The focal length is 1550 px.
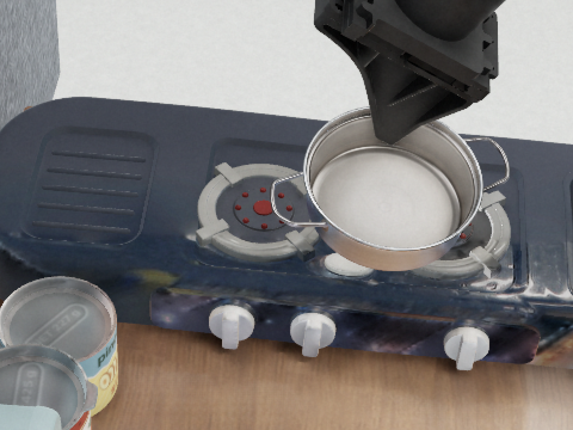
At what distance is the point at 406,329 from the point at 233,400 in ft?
0.36

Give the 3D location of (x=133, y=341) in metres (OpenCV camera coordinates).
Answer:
(-0.092, 0.076, 0.932)

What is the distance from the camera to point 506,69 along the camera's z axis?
221.7cm

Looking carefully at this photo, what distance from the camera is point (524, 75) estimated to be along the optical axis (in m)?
2.21

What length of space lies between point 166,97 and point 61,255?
48.43 inches

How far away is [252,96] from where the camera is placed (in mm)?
2145

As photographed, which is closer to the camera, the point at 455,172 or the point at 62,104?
the point at 455,172

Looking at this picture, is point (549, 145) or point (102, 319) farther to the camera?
point (549, 145)

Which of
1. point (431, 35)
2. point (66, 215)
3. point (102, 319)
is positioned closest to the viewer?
point (431, 35)

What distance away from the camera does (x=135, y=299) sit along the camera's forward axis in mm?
925

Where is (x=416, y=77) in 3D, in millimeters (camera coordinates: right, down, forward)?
(70, -75, 844)

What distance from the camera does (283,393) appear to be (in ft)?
2.99

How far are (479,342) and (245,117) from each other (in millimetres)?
223

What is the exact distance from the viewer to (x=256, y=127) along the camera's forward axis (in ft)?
3.31

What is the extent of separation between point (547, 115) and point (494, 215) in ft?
4.01

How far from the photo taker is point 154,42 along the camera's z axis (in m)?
2.22

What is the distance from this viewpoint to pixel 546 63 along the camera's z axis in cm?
223.2

